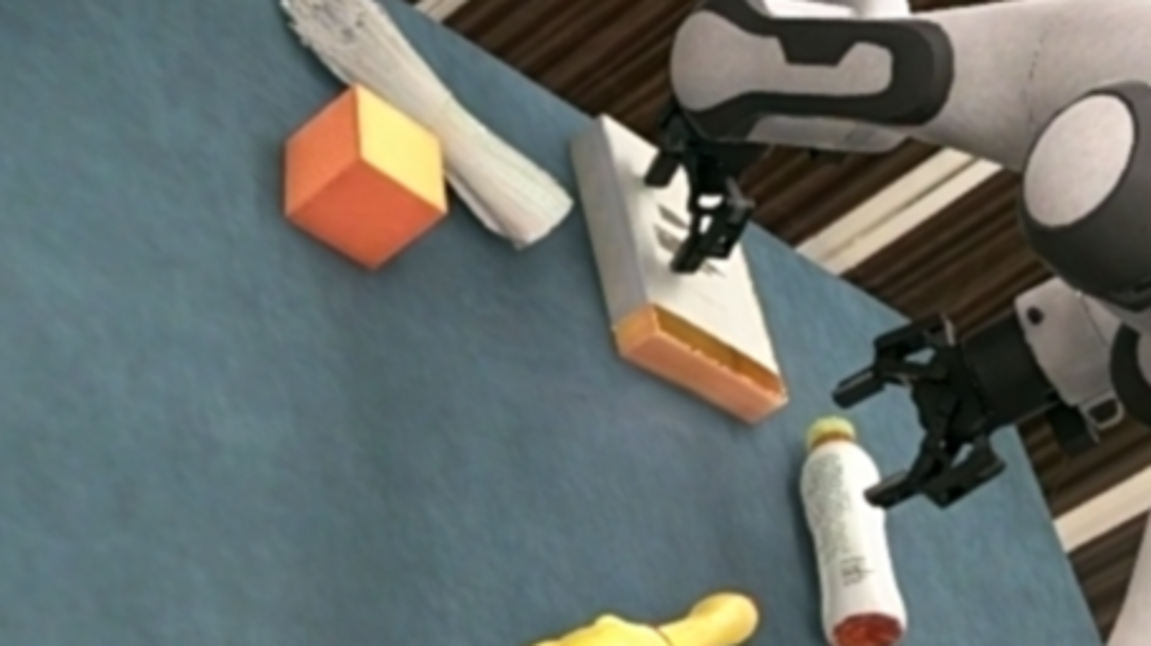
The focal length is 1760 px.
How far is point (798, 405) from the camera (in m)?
1.589
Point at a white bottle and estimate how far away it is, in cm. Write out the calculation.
Pixel: (864, 629)
Opposite edges: (815, 550), (883, 537)
Size in the image = sqrt((883 - 815)**2 + (550 - 537)**2) = 69 px
Real size ~ 5.6 cm
Depth = focal length * real size / size in the image = 1760 * 5.6 / 69 = 142.8 cm
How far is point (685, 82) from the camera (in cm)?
114.4
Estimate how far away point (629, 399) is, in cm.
133.7
